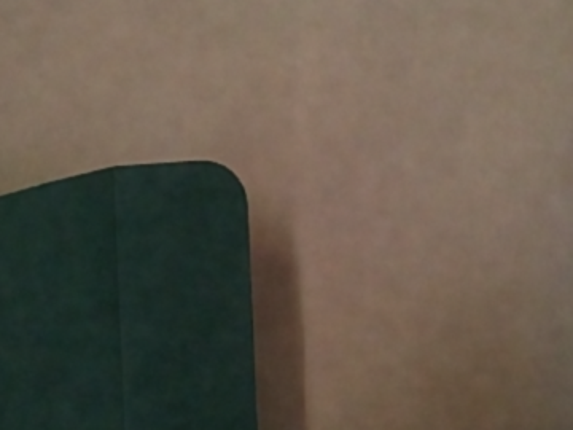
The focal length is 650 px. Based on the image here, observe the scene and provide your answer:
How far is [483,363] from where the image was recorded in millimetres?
232

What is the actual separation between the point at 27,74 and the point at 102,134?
35 millimetres

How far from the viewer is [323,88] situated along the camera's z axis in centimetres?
23.9

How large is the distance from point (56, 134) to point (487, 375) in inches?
6.95

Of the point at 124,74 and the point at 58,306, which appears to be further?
the point at 124,74

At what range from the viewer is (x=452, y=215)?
0.775ft

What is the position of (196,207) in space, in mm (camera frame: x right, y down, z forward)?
(-22, -2, 161)

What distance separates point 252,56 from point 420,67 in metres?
0.060

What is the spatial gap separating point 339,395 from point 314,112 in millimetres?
102

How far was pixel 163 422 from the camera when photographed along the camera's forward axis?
0.512 feet

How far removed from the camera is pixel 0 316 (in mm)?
196

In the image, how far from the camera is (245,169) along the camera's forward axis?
0.773 feet

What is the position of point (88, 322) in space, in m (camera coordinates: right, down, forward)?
(-0.052, 0.028, 0.167)

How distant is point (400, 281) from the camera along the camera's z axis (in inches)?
9.20

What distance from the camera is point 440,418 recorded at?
23.0 centimetres

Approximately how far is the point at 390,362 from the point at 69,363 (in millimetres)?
113

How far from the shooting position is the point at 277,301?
9.13 inches

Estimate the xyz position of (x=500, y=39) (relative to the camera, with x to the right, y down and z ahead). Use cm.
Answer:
(7.6, -6.2, 24.2)

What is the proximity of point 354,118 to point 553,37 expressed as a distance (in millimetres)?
76
